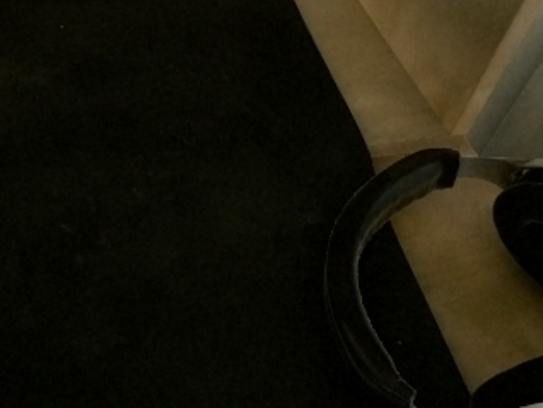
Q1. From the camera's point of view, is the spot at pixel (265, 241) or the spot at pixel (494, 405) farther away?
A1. The spot at pixel (265, 241) is the farther one.

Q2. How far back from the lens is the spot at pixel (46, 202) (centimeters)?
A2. The depth is 38.0 cm.

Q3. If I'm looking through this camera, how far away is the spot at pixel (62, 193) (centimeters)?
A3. It's 38.4 cm away.

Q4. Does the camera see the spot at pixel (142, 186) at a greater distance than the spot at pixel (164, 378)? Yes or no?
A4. Yes

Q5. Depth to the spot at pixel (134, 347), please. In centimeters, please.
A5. Maybe 34.2 cm.

